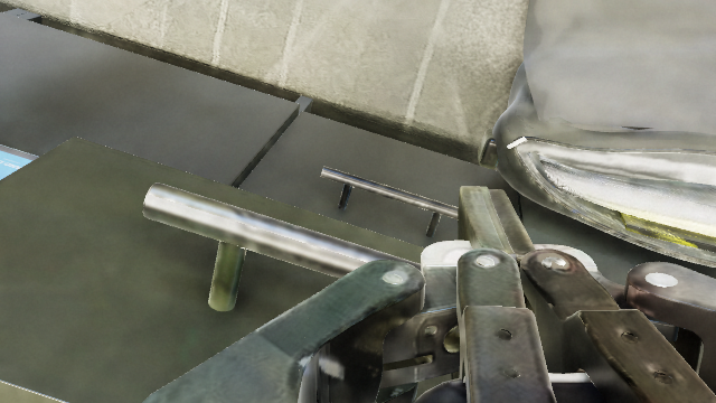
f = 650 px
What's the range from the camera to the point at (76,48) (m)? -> 0.867 m
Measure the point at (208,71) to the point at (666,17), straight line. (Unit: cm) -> 64.1 cm
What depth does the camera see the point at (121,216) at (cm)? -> 25.2 cm
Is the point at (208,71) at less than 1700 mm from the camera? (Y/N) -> Y
